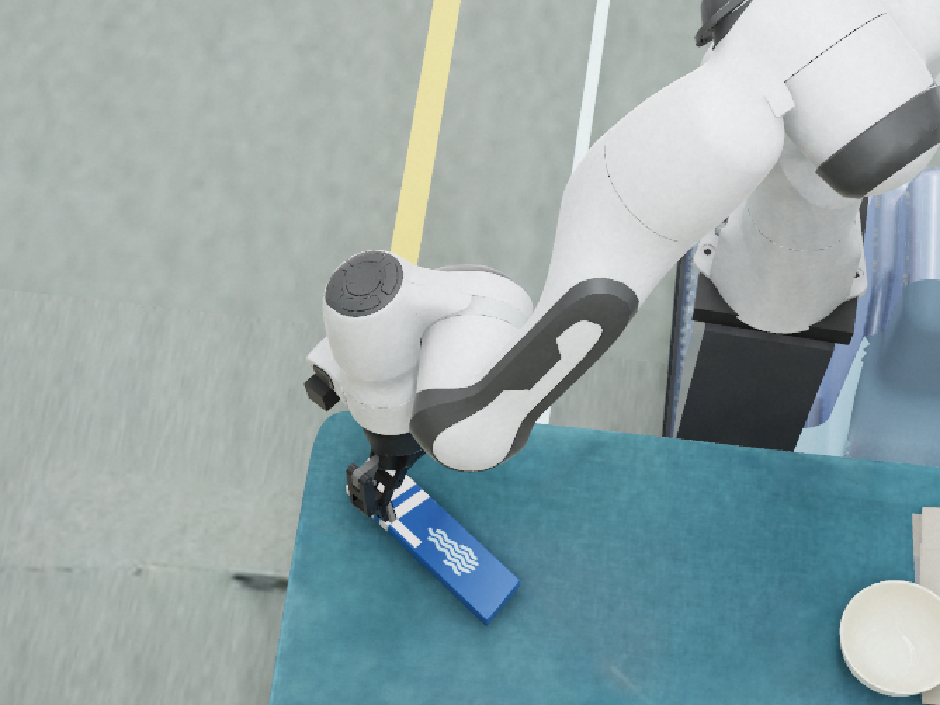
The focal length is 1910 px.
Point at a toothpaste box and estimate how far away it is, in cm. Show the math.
Location: (461, 549)
Edge pixels: (428, 570), (466, 529)
Apparent size = sqrt((466 - 428)^2 + (570 - 529)^2) = 56 px
Real size ≈ 5.7 cm
Depth = focal length * real size / apparent size = 1910 * 5.7 / 56 = 194.4 cm
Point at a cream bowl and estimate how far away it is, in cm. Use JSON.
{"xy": [890, 621], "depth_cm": 191.0}
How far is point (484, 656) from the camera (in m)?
1.903
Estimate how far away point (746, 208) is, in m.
1.930
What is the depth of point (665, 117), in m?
1.396
